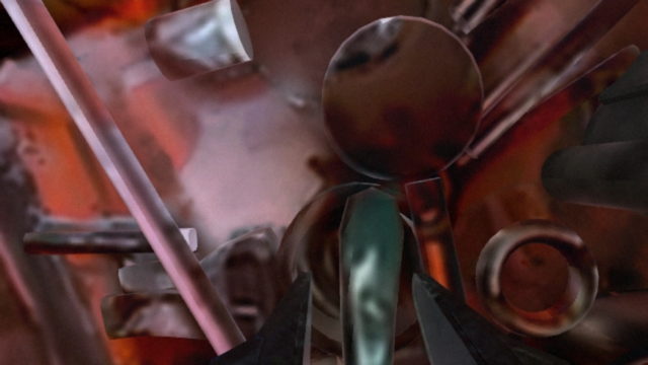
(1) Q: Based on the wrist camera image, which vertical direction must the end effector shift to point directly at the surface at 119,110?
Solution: up
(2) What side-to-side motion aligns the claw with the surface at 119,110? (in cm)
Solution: 7.5 left
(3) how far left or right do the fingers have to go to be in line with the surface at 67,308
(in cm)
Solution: 9.4 left
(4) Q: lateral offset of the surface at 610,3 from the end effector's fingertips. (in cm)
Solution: 7.3 right
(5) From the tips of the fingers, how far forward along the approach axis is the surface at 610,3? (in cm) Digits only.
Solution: 4.1
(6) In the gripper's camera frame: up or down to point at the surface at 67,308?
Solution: down
